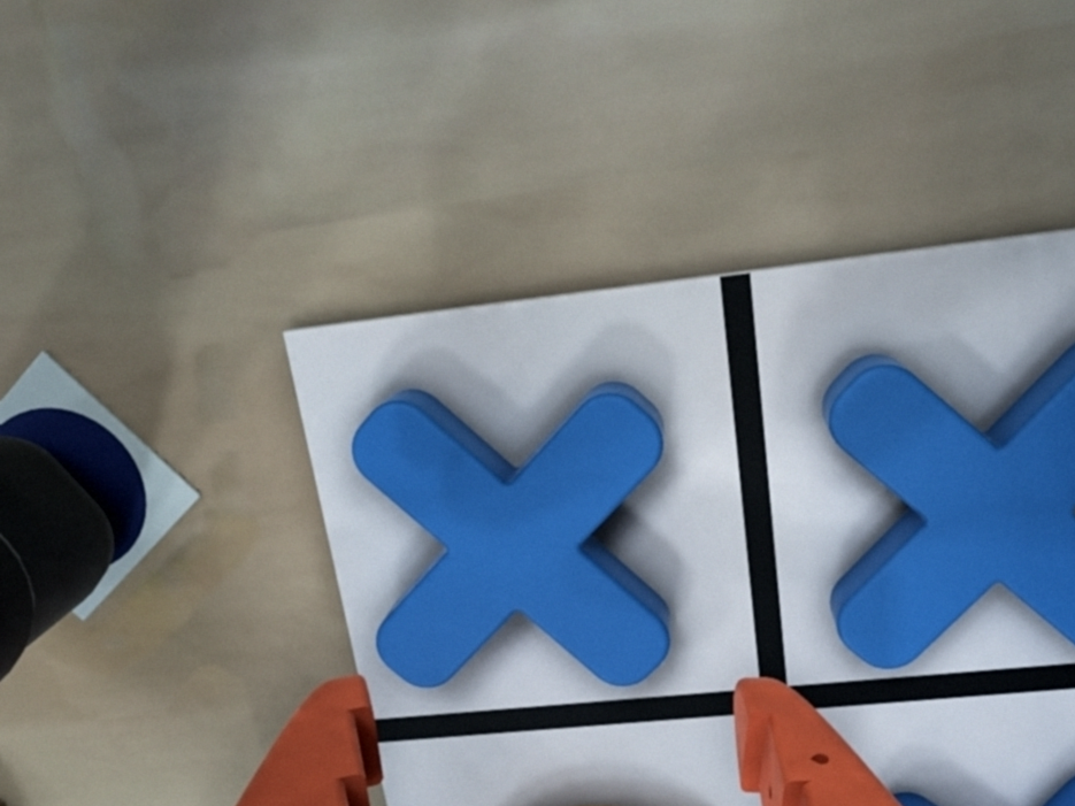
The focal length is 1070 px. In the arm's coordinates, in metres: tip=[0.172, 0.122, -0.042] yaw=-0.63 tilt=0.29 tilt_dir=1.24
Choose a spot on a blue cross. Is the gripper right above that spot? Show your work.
Blue cross: at (499, 520)
Where the gripper would land: (604, 612)
Gap right in the picture ≈ -0.013 m
Gap up in the picture ≈ 0.013 m
Picture right, in the arm's axes = (cos(yaw), sin(yaw)) = (cos(-0.63), sin(-0.63)) = (0.808, -0.589)
Picture up, in the arm's axes = (-sin(yaw), cos(yaw)) = (0.589, 0.808)
Move = gap right × picture right + gap up × picture up = -0.013 × (0.808, -0.589) + 0.013 × (0.589, 0.808) = (-0.003, 0.018) m
New position = tip + move = (0.172, 0.122) + (-0.003, 0.018) = (0.169, 0.140) m
Distance to move = √((-0.003)² + 0.018²) = 0.018 m
Lined up (within 0.02 m)? 0.018 < 0.02, so yes
